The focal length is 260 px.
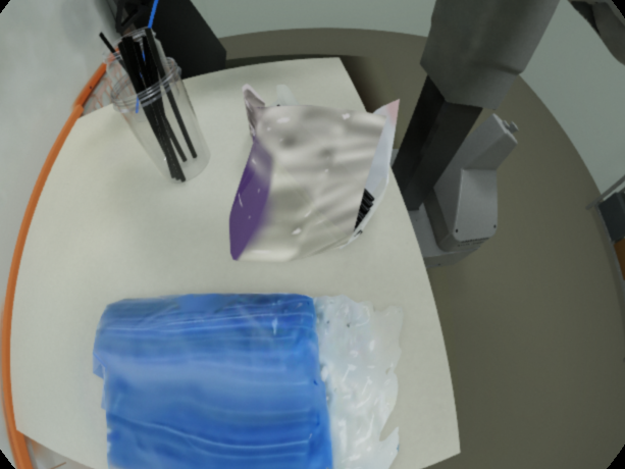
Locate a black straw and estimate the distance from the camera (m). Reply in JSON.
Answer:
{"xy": [162, 74], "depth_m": 0.272}

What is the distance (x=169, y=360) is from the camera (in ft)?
0.800

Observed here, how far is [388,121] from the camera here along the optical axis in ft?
0.873

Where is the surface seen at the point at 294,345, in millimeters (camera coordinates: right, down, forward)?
(-20, 121, 268)

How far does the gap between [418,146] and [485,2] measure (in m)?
0.432

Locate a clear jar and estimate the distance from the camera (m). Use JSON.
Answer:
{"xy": [175, 146], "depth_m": 0.313}

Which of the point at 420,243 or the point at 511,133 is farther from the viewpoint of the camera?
the point at 420,243

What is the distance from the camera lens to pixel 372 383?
266 millimetres

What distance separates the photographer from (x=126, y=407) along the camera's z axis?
8.41 inches

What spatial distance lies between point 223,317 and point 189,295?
0.059 m

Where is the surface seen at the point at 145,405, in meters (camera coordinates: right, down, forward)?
(-0.196, 0.202, 0.217)

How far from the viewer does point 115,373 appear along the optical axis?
0.228m

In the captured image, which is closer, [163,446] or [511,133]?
[163,446]

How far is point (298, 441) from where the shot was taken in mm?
213

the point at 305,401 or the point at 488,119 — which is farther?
the point at 488,119

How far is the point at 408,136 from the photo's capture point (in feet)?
2.283

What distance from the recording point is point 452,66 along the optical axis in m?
0.392

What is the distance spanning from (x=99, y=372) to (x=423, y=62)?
86.3 centimetres

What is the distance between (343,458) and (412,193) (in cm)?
77.4
